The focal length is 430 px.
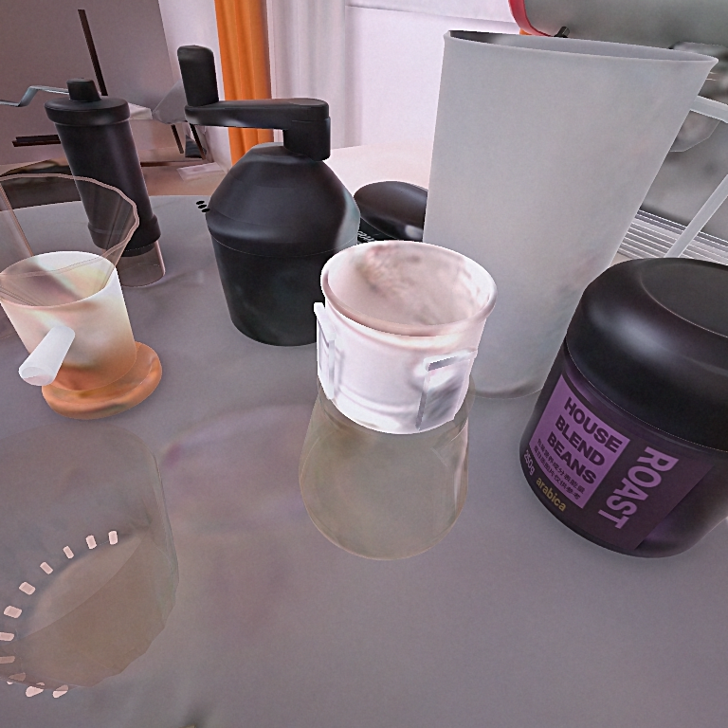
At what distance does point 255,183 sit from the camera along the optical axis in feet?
0.929

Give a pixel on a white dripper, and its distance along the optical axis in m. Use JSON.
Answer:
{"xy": [391, 294], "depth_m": 0.201}

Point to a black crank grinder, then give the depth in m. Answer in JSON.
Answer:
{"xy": [254, 235], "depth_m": 0.284}

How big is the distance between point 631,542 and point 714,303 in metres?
0.121

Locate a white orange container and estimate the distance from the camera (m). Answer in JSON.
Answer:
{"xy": [101, 343], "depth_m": 0.269}

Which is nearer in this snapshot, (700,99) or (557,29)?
(700,99)

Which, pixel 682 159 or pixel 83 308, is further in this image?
pixel 682 159

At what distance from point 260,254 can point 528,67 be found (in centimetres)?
18.3

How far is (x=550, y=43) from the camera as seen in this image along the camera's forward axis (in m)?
0.277

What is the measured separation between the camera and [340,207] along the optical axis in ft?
0.994

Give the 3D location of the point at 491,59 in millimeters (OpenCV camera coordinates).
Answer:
(58, -138, 196)

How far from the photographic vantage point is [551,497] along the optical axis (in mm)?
238

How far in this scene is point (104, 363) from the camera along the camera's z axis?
27.8 cm

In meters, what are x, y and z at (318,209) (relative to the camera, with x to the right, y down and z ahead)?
(-0.031, -0.104, 0.290)

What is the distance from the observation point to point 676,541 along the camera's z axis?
0.706 ft

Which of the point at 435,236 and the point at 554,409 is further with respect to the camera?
the point at 435,236

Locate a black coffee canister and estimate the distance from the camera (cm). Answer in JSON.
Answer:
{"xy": [563, 458], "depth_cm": 22.3}

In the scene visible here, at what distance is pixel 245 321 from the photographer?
339 millimetres

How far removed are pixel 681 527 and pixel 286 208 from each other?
0.280 metres

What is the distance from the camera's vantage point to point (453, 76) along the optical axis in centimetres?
21.9

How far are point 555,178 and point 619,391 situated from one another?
0.106 metres
